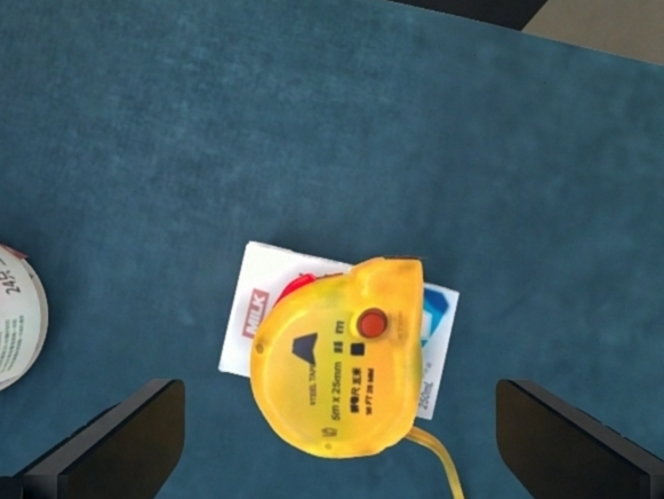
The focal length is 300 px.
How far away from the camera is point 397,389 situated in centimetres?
10.9

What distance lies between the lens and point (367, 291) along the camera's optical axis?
111 millimetres

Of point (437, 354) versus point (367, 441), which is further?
point (437, 354)

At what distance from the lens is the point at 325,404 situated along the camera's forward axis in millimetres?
108

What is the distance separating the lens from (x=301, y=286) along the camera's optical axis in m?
0.120

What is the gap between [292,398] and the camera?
107 millimetres

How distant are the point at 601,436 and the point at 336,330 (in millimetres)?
72

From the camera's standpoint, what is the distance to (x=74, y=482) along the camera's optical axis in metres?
0.045

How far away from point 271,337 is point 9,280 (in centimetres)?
16.8

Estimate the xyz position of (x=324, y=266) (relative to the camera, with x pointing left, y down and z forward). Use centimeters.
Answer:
(0.4, 0.9, 14.6)

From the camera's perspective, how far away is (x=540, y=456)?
0.218 feet

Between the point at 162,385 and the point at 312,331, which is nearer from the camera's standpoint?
the point at 162,385

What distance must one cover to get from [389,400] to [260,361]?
4.9 centimetres

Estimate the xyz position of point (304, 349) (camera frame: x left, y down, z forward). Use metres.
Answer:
(0.010, 0.037, 0.109)

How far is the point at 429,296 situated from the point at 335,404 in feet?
0.223

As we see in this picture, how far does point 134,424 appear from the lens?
59 mm
